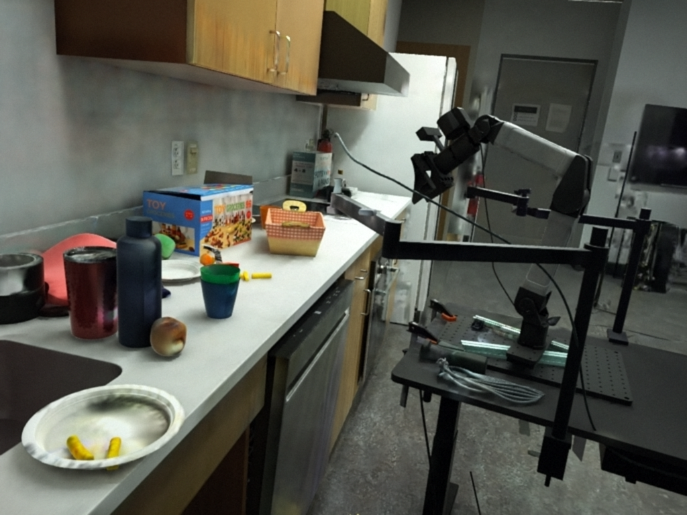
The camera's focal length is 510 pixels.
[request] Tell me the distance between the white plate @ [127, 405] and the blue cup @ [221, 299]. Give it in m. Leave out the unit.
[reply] 0.34
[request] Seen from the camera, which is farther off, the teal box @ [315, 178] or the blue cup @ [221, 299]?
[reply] teal box
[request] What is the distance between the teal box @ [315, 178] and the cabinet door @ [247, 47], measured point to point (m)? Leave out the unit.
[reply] 1.41
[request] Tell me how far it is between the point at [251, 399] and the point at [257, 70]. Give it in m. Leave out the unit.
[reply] 0.90
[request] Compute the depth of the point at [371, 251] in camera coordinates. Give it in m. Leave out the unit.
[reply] 2.11
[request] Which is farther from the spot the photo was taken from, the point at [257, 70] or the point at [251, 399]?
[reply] point at [257, 70]
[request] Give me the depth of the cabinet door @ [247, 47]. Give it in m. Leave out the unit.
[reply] 1.33
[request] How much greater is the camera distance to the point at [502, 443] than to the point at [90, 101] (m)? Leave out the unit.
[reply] 0.93
